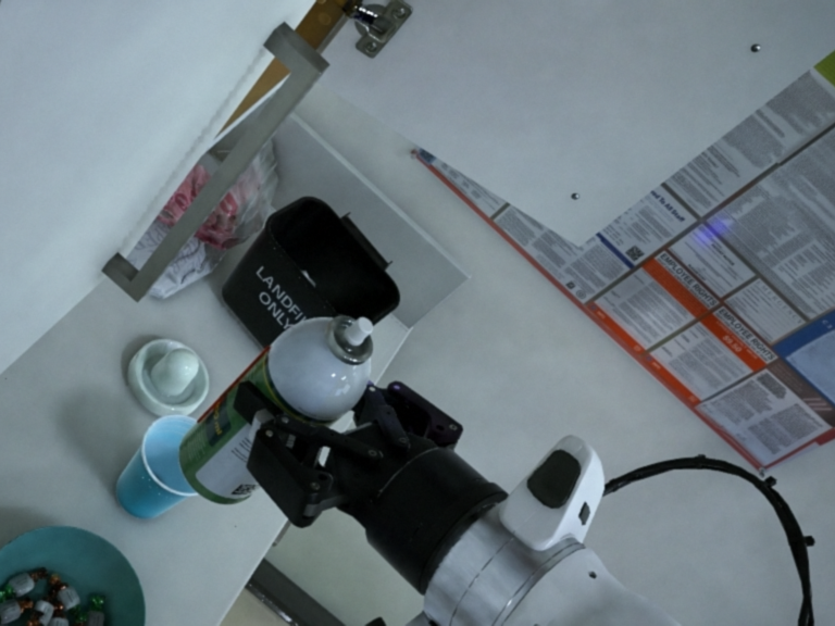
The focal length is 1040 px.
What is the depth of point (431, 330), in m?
1.587
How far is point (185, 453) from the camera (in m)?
0.724
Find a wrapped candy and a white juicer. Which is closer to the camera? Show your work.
Wrapped candy: pixel (2, 611), depth ≈ 103.4 cm
White juicer: pixel (164, 380), depth ≈ 126.1 cm
Compare the depths: 103.4 < 126.1
Answer: wrapped candy
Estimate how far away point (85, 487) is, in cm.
117.0
